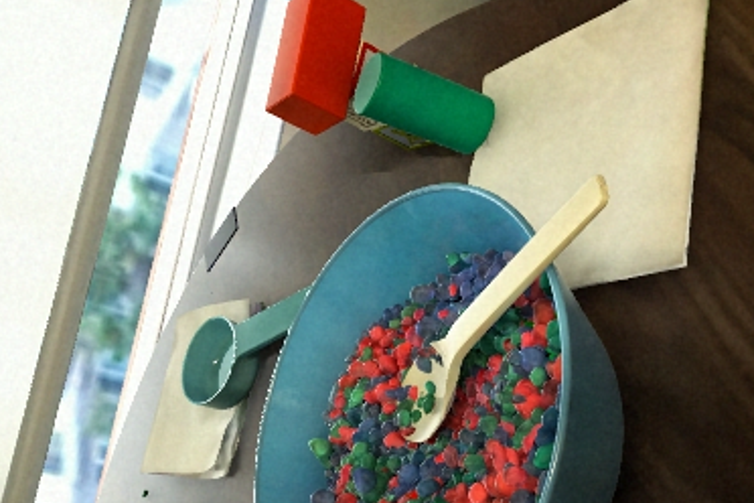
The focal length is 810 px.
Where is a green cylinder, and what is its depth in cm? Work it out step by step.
Location: (426, 94)
Edge pixels: (358, 79), (490, 128)
Span in pixels = sqrt((490 - 358)^2 + (128 - 79)^2) = 141 px
True span ≈ 6.5 cm
Distance from the camera = focal length * true span / span in pixels = 810 * 6.5 / 141 = 37.3 cm
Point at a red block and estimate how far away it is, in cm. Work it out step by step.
Location: (321, 96)
Edge pixels: (277, 48), (354, 64)
Span in pixels = sqrt((354 - 277)^2 + (64 - 48)^2) = 79 px
True span ≈ 3.8 cm
Distance from the camera = focal length * true span / span in pixels = 810 * 3.8 / 79 = 39.0 cm
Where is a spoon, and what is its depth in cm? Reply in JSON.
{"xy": [528, 266], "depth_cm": 23.7}
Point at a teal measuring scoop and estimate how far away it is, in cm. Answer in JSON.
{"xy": [221, 376], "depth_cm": 54.5}
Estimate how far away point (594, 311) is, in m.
0.31
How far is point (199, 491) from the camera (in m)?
0.55
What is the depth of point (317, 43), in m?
0.37
